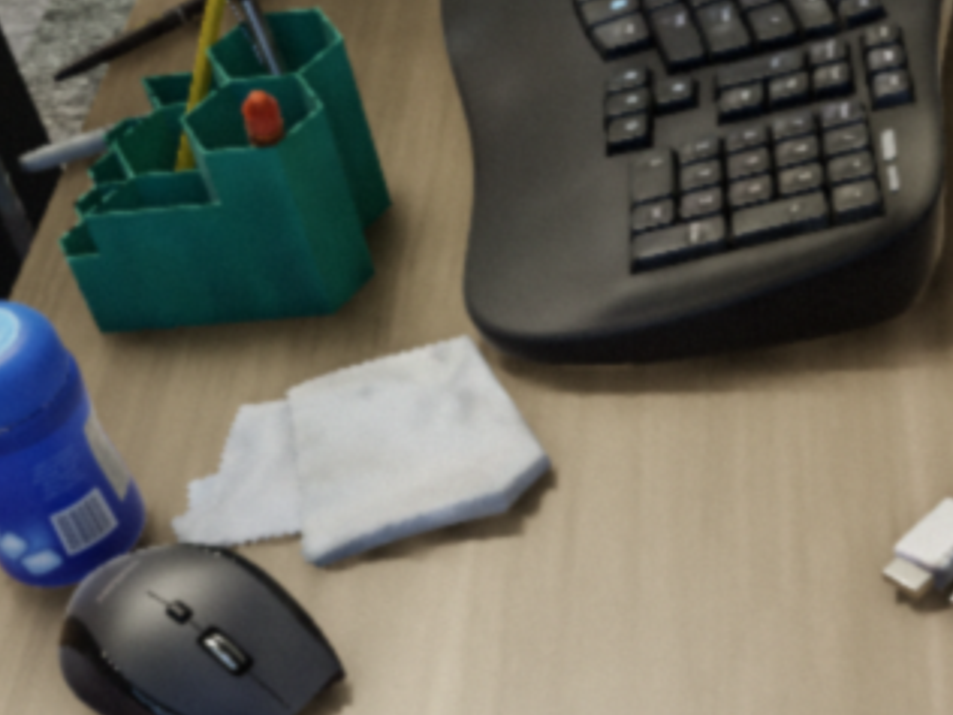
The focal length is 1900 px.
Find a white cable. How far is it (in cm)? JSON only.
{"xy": [939, 544], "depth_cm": 65.6}
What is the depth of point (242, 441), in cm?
75.4
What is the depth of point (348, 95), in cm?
81.4
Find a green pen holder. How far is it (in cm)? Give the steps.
Pixel: (315, 188)
Edges: (66, 233), (373, 140)
Apparent size = √((373 - 66)² + (233 - 140)²) = 321 px
True size ≈ 13.7 cm
Depth = focal length × true size / apparent size = 1900 × 13.7 / 321 = 81.1 cm
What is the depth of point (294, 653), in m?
0.651
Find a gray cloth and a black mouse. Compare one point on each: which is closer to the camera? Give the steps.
Gray cloth: at (339, 438), depth ≈ 74.0 cm
Black mouse: at (197, 656), depth ≈ 64.0 cm
Comparison: 64.0 < 74.0
Answer: black mouse
